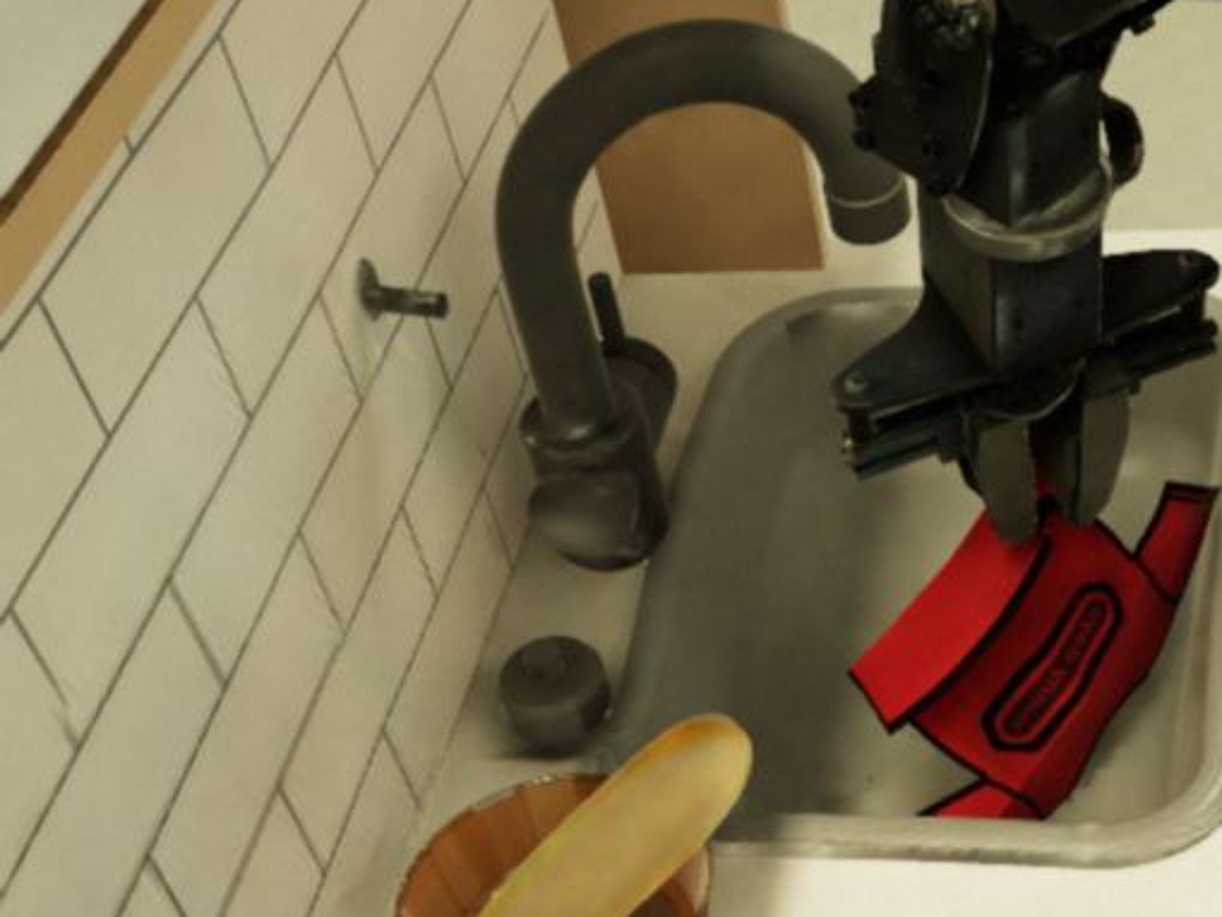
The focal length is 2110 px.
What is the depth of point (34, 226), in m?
0.304
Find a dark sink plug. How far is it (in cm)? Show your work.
Position in the image: (550, 670)
Edge pixels: (536, 638), (570, 741)
Apparent span = √((570 − 536)² + (741 − 638)²) = 108 px
Physical span ≈ 3.1 cm
Depth = focal length × physical span ÷ apparent span = 2110 × 3.1 ÷ 108 = 60.6 cm
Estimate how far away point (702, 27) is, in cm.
54.0
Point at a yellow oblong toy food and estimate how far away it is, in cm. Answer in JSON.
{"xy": [615, 872], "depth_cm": 52.4}
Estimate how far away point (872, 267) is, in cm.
75.1
